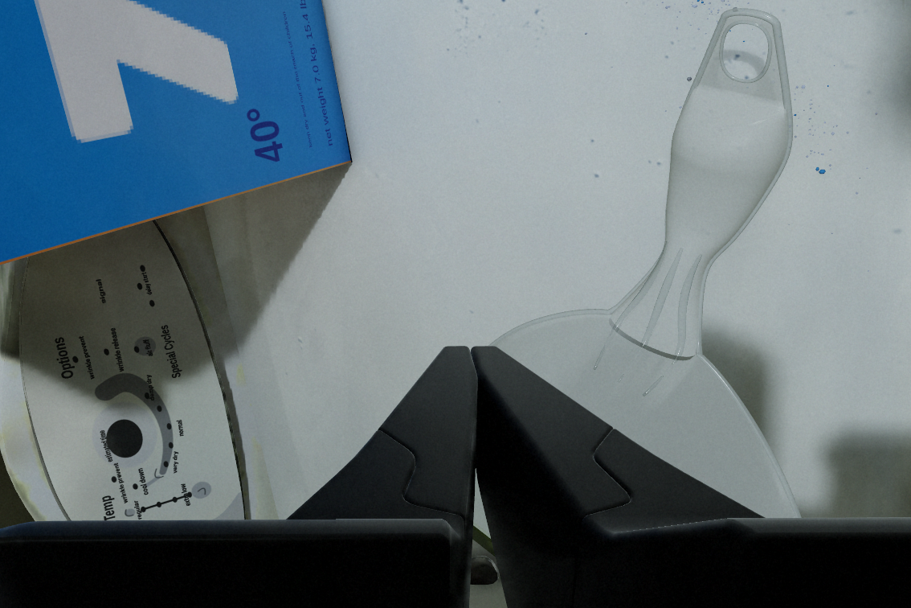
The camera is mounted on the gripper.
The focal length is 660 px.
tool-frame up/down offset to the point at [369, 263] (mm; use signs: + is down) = 78
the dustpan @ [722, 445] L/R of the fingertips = right
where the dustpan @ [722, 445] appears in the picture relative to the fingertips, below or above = below
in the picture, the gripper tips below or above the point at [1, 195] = below
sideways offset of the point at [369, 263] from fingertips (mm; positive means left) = 32
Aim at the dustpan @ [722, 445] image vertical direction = down
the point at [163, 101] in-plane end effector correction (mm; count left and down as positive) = 118, -22
